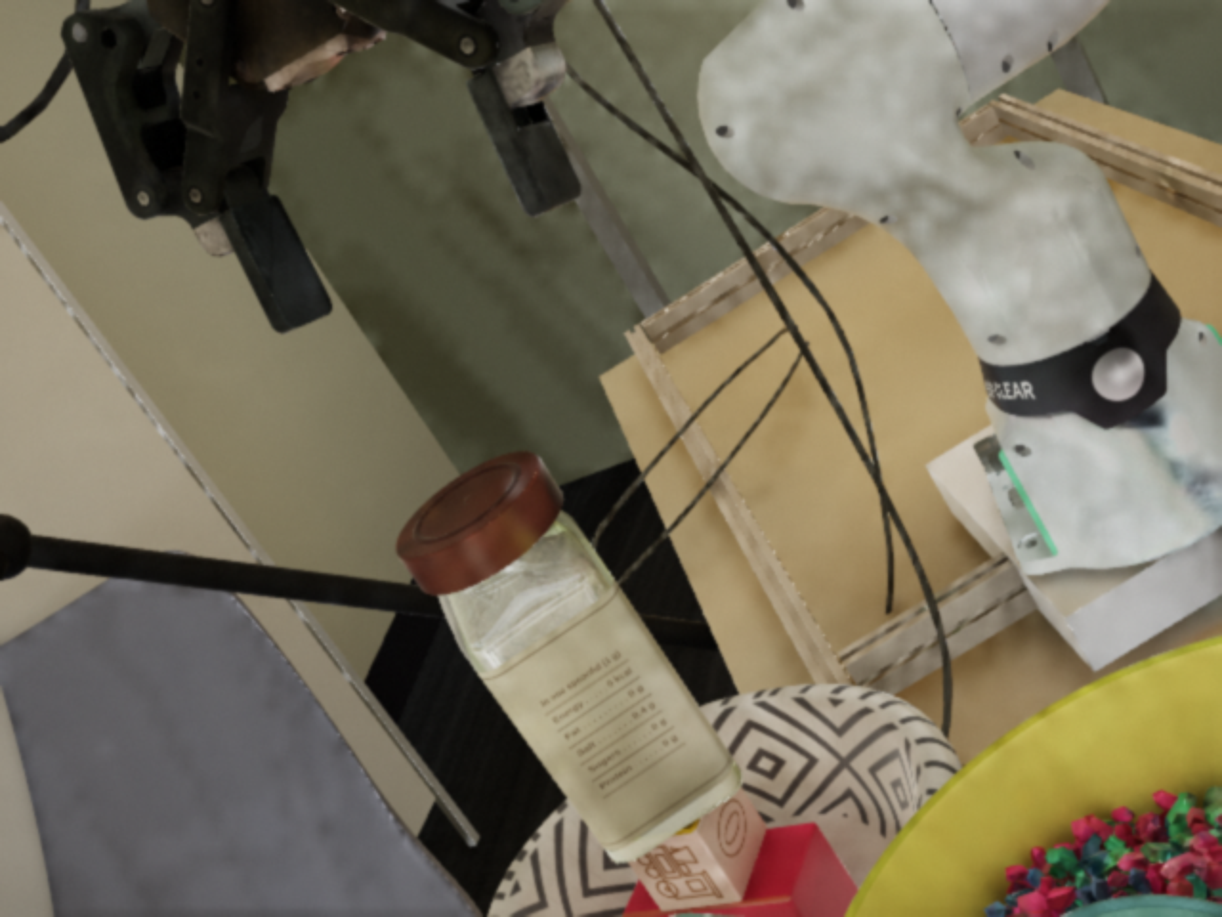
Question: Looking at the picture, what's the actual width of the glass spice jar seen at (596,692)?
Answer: 1.7 in

